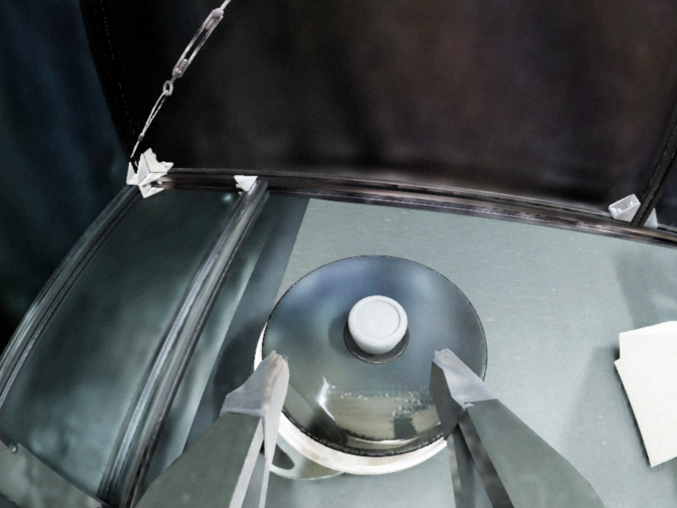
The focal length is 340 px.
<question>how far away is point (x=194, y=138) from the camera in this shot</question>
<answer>Around 34.9 cm.</answer>
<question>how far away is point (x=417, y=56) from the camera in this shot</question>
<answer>Around 25.1 cm.</answer>
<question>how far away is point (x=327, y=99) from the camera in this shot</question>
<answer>Around 29.6 cm.</answer>
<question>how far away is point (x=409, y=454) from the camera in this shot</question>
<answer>Around 17.4 cm.</answer>
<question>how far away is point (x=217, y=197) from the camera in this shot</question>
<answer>Around 36.6 cm.</answer>
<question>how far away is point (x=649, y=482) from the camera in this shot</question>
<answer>Around 13.1 cm.</answer>
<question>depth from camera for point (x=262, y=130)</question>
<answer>I'd estimate 33.1 cm.</answer>
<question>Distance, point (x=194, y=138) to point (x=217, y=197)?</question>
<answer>Just about 7.2 cm.</answer>
